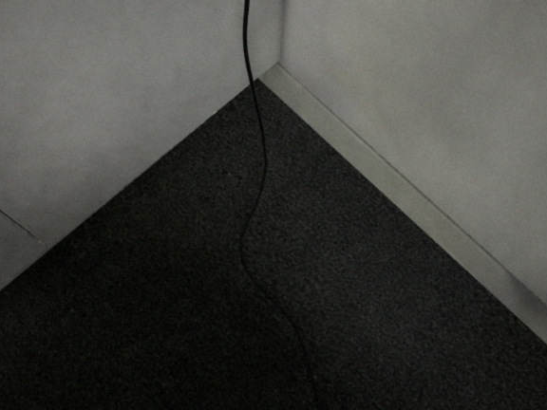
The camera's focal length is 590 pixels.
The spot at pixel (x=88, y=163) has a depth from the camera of 38.3 inches.
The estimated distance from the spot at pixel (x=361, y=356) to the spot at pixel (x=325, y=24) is 25.2 inches.
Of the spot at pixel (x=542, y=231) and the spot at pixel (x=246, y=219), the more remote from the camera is the spot at pixel (x=246, y=219).
